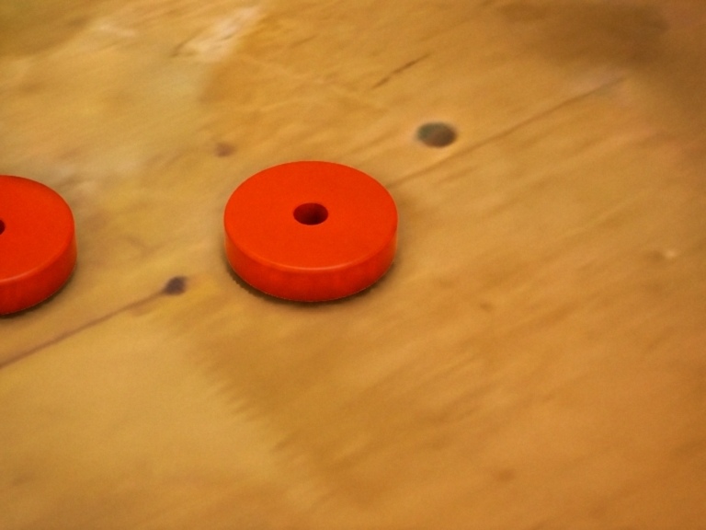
The red disc located at [267, 228] and the spot at pixel [604, 344] are 74 mm apart.
From the lens, the spot at pixel [585, 197] is about 444 mm away.
The camera is separated from the red disc located at [267, 228] by 420 mm.
The spot at pixel [87, 422] has a depth from the camera of 390 mm.
